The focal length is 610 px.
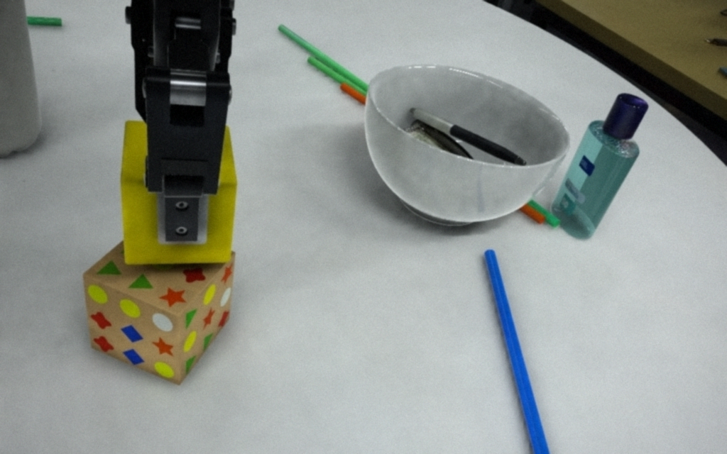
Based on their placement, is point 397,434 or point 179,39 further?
point 397,434

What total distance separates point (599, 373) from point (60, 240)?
348 millimetres

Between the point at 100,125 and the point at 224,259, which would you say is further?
the point at 100,125

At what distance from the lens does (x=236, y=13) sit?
2.383 feet

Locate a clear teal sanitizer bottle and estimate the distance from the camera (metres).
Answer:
(597, 169), 0.461 metres

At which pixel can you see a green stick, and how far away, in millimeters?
(342, 80), 625 millimeters

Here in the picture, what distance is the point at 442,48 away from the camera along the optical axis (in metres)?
0.769

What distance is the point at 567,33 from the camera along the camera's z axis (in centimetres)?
107.2

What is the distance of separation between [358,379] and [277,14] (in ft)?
1.783

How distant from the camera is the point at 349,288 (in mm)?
399

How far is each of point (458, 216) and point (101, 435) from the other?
0.864ft

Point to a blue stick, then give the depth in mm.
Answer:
(509, 328), 388 mm

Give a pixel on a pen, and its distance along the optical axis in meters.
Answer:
(488, 145), 0.432 meters

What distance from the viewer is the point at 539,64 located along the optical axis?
795mm

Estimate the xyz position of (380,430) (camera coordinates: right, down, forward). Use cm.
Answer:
(0.9, 10.7, 32.0)

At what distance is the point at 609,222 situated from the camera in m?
0.526

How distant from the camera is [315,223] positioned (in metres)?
0.445

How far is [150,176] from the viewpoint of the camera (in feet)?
0.730

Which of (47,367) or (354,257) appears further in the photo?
(354,257)

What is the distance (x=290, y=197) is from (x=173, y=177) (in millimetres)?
235

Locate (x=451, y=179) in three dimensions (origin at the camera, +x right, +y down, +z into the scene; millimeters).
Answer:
(58, -31, 403)
